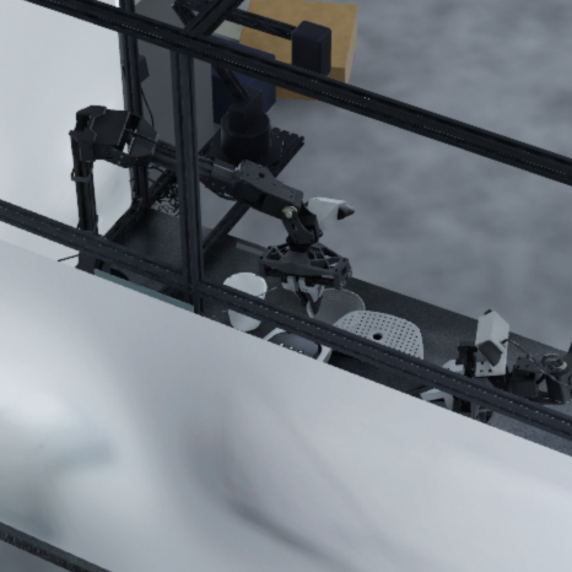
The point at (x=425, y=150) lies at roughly 467cm from the camera.
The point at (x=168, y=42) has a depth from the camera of 201cm.
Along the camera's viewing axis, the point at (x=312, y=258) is 292cm out.
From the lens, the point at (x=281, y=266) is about 292cm away.
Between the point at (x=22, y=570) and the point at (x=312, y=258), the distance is 115cm.
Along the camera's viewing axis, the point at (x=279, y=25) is 323cm out.
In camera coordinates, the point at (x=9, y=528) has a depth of 281cm.
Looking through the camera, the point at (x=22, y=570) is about 368cm away.
